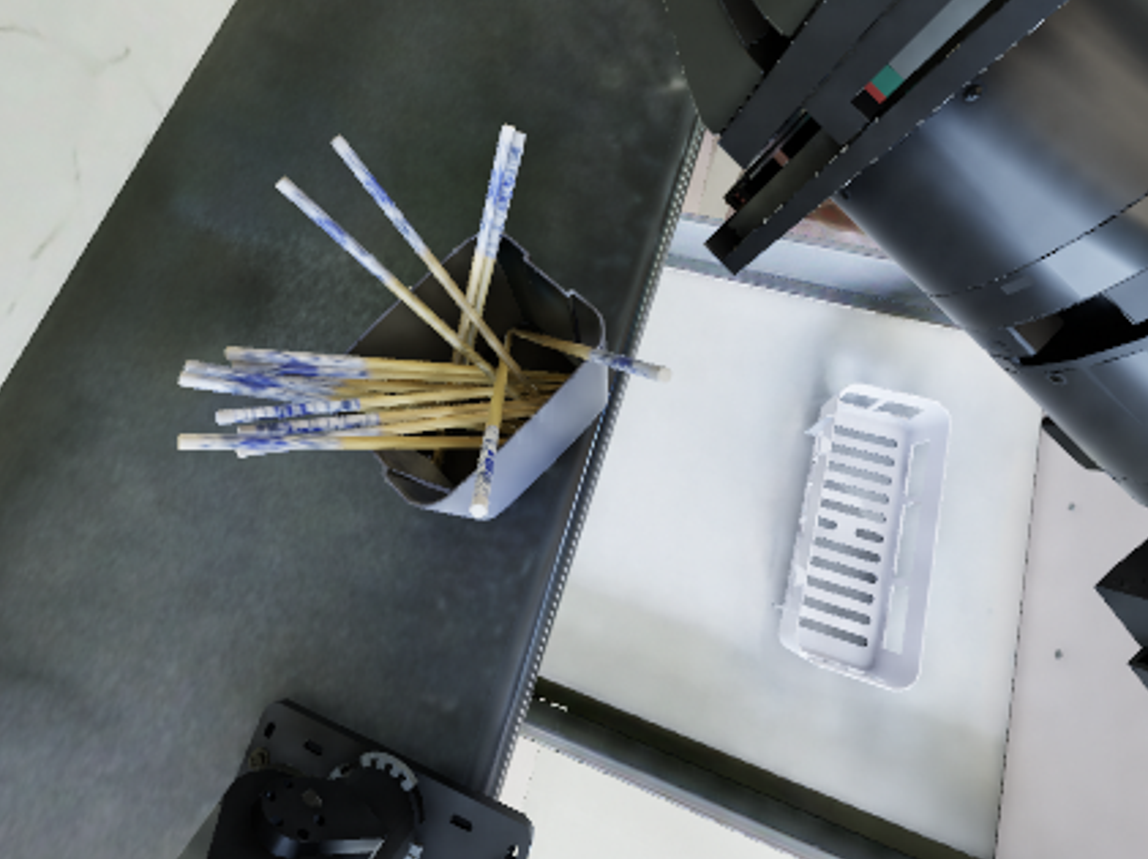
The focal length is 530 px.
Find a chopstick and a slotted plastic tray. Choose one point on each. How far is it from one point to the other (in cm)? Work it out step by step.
Chopstick: pixel (355, 421), depth ≈ 29.5 cm
Slotted plastic tray: pixel (920, 426), depth ≈ 52.5 cm
Offset in the image plane ≈ 48.3 cm
Depth offset = 52.5 − 29.5 = 23.0 cm
Distance = √(offset in the image plane² + depth offset²) = √(48.3² + 23.0²) = 53.5 cm
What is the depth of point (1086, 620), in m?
0.423
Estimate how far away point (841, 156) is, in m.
0.106
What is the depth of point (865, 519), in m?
0.529
